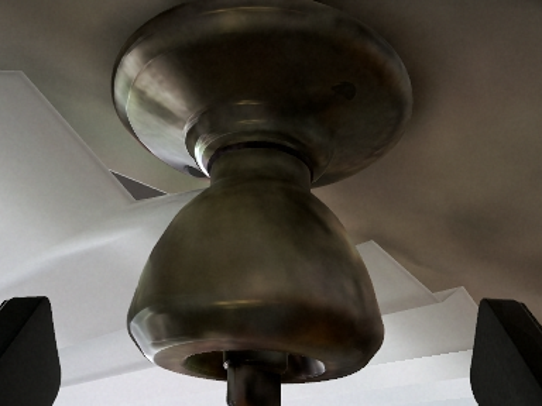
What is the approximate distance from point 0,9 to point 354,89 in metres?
0.068

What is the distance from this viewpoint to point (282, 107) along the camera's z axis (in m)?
0.116

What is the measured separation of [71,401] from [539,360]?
401mm

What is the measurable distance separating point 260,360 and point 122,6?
68mm

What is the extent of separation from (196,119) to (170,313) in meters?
0.044

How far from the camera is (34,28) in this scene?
114mm

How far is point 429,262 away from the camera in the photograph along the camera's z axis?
220mm

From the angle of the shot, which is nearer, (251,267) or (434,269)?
(251,267)

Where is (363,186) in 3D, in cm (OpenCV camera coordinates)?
(2.6, -0.5, 16.8)

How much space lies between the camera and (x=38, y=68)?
124 mm

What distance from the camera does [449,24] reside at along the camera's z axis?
11.2 centimetres

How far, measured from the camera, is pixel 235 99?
116 mm

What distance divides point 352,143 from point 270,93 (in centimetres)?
2.5

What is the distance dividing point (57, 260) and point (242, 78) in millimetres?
98

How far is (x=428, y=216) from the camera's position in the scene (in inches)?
7.29

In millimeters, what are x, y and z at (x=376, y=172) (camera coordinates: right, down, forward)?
(29, -8, 161)

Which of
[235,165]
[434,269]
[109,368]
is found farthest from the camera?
[109,368]

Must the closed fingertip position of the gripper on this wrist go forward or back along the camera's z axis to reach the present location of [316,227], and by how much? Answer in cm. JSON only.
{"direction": "back", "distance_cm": 2.5}

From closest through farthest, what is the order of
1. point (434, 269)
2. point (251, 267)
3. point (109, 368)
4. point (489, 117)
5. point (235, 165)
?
1. point (251, 267)
2. point (235, 165)
3. point (489, 117)
4. point (434, 269)
5. point (109, 368)

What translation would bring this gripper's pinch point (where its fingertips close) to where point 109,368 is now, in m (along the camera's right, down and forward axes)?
(-0.088, 0.068, 0.200)

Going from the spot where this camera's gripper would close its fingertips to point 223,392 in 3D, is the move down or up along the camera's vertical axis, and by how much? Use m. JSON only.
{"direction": "down", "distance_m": 0.101}

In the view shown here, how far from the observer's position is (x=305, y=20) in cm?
10.5

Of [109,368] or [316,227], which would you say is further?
[109,368]

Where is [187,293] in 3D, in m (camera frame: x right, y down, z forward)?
(-0.013, 0.014, 0.092)

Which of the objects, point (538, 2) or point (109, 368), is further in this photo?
point (109, 368)

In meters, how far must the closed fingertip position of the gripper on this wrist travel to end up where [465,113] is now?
0.064

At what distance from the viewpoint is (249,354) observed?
4.11 inches
